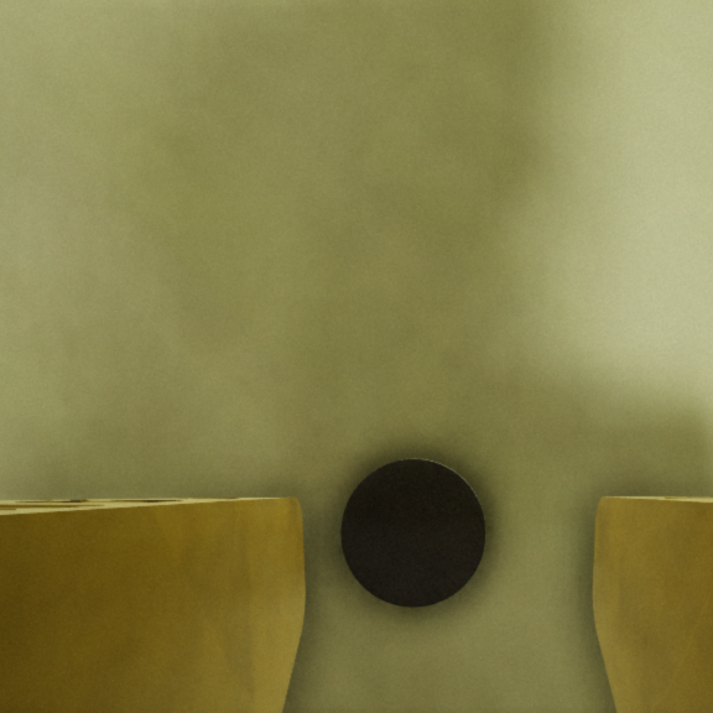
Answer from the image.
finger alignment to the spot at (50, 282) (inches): left 2.2; up 1.1
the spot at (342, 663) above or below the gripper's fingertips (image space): below
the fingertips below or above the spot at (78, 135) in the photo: below
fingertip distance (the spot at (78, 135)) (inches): 3.2
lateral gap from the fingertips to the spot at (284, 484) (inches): left 0.9
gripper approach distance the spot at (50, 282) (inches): 1.2
